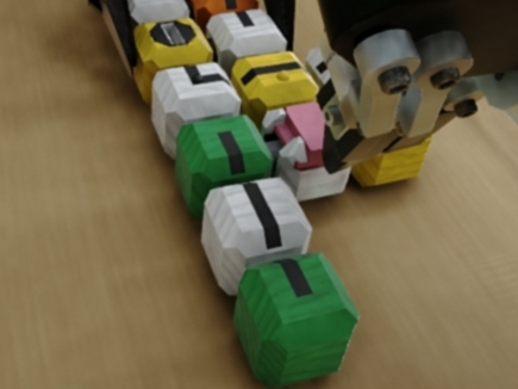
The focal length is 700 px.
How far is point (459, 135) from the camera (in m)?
0.29
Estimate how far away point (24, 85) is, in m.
0.30
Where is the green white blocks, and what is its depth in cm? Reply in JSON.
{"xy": [289, 329], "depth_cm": 18.4}
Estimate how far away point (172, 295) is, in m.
0.22
